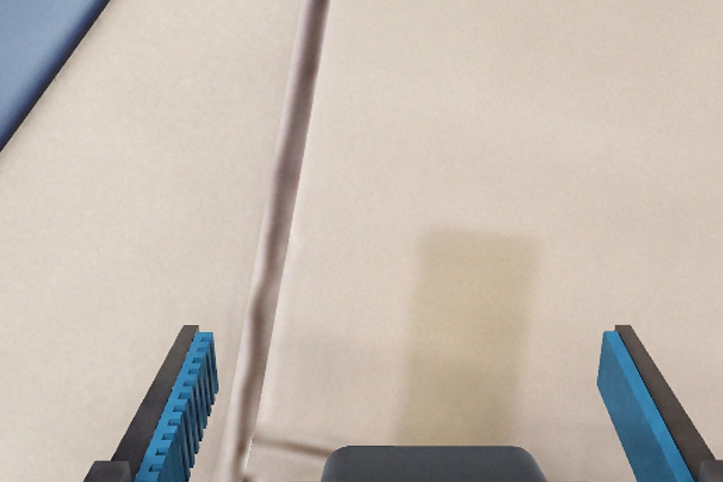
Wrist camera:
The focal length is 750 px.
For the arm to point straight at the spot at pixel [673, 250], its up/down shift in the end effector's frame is 2.8 cm down.
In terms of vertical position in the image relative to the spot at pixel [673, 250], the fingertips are further down.
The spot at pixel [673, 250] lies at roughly 28.9 cm from the camera.
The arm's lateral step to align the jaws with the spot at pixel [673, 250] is 10.7 cm right.
